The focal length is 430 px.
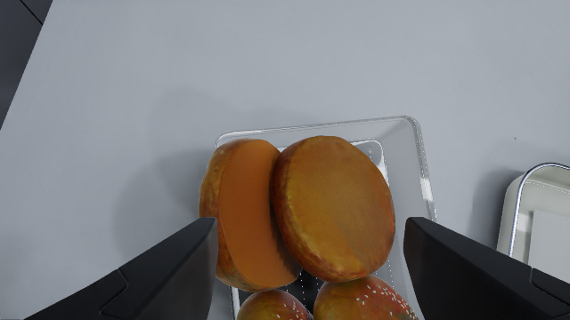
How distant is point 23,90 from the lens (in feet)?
0.98

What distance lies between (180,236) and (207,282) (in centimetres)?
1.2

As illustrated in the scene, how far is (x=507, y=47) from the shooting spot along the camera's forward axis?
14.25 inches

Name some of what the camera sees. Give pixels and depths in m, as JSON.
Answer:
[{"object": "brown plain bun", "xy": [335, 216], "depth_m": 0.268}]

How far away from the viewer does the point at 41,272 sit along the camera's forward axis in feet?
0.93

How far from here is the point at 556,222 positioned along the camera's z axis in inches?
13.35

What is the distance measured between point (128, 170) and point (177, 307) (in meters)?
0.24

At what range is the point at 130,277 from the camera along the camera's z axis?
0.07m

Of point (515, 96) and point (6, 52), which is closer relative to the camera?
point (515, 96)

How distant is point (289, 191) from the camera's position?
0.837ft

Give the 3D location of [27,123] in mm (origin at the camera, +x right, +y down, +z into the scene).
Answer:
(-179, -26, 296)

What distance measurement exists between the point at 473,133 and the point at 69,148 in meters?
0.31

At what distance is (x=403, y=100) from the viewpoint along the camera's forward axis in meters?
0.34

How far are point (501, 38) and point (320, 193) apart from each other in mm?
224

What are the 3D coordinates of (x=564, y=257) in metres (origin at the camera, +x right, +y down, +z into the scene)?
(0.220, 0.077, 0.337)

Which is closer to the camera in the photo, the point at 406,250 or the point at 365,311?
the point at 406,250

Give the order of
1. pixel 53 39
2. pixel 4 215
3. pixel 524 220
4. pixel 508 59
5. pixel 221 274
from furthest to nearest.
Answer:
pixel 508 59 > pixel 524 220 > pixel 53 39 > pixel 4 215 > pixel 221 274

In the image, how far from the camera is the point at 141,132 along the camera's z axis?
0.31 m
